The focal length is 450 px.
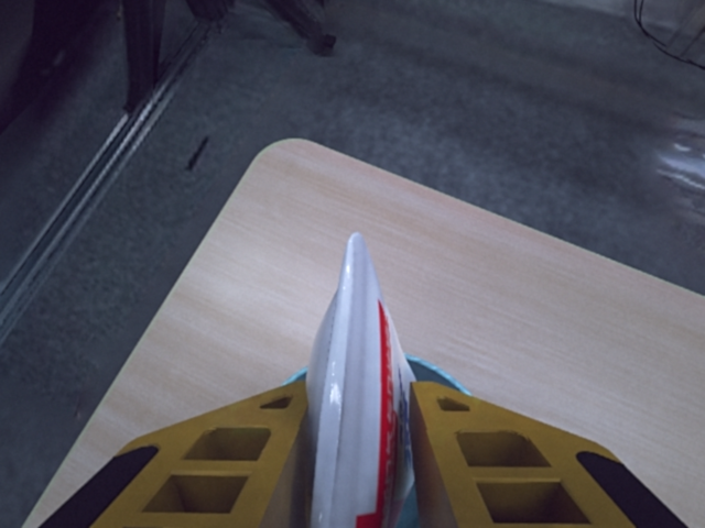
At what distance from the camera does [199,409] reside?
0.247 meters

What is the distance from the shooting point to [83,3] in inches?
48.11

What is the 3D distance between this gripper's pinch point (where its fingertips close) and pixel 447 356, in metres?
0.164

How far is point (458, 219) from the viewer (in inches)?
10.94

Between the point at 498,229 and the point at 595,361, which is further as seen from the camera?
the point at 498,229

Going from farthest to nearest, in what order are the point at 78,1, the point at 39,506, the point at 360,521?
1. the point at 78,1
2. the point at 39,506
3. the point at 360,521

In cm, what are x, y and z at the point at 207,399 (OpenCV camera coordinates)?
(-8.0, 7.6, 24.8)

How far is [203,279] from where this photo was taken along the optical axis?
0.893ft

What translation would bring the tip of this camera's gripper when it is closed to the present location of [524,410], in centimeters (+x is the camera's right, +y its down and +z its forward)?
(9.0, 5.0, 14.3)

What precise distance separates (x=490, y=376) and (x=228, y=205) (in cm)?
19.0

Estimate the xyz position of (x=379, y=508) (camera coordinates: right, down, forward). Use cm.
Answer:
(0.4, 3.8, 7.0)

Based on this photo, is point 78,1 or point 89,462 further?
point 78,1

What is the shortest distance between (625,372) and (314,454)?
23.1 centimetres

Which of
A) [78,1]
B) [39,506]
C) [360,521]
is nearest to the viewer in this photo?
[360,521]

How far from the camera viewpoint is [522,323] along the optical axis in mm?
254

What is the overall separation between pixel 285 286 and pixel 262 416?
0.637 feet

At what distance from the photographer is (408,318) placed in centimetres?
25.8

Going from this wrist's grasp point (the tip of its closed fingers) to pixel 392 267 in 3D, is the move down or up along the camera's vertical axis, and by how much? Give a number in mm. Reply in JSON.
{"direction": "up", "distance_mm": 27}

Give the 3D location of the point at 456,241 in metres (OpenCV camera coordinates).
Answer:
(0.064, -0.014, 0.273)

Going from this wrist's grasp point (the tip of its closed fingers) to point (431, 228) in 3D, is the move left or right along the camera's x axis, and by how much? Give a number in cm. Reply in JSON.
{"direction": "right", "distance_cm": 4.6}

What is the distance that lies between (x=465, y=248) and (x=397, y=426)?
0.656ft

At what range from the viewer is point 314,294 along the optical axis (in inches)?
10.47

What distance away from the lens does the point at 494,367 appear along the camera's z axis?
0.247 m

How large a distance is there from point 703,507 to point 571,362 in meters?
0.088

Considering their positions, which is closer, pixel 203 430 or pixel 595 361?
pixel 203 430

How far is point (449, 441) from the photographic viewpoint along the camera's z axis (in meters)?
0.067
